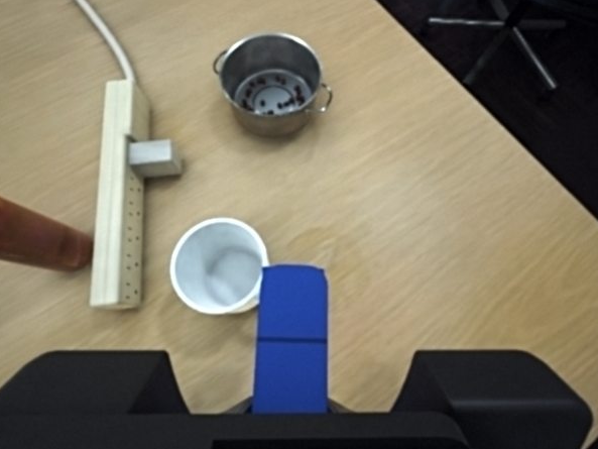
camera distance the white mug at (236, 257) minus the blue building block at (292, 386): 22.0 cm
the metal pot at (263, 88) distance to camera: 41.2 cm
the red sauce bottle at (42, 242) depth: 27.1 cm
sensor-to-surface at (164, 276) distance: 33.6 cm
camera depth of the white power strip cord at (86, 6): 43.7 cm
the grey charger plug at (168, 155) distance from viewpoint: 33.6 cm
